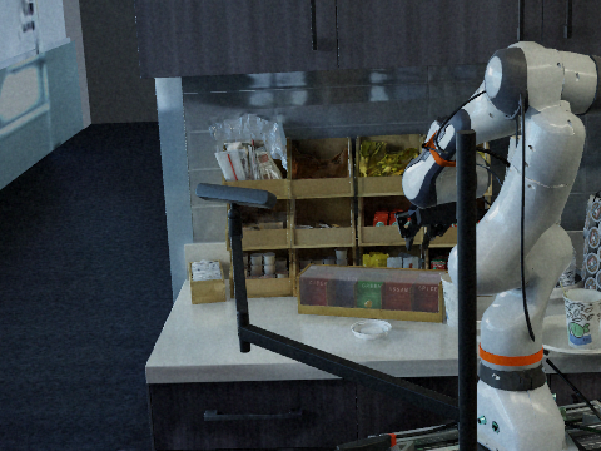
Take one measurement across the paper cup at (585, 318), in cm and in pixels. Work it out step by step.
Actual span ≈ 7.2 cm
Edge pixels: (565, 318), (600, 318)
Span in pixels = 600 − 565 = 35 px
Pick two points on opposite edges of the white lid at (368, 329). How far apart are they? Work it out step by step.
Actual span ≈ 8.8 cm
Edge pixels: (352, 329), (390, 329)
Span in pixels = 390 − 352 = 38 px
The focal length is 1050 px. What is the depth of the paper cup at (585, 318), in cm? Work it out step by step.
Depth = focal length × actual span ÷ span in pixels = 1050 × 7.2 ÷ 35 = 216.0 cm
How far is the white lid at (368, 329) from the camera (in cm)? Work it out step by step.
Depth = focal length × actual span ÷ span in pixels = 1050 × 8.8 ÷ 38 = 243.2 cm
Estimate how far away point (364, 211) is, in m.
2.805
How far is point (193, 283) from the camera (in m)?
2.681
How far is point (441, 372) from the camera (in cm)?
228.2
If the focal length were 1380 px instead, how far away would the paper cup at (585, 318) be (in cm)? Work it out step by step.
Depth = focal length × actual span ÷ span in pixels = 1380 × 7.2 ÷ 35 = 283.9 cm
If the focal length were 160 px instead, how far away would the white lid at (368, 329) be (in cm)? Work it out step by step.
Depth = focal length × actual span ÷ span in pixels = 160 × 8.8 ÷ 38 = 37.1 cm
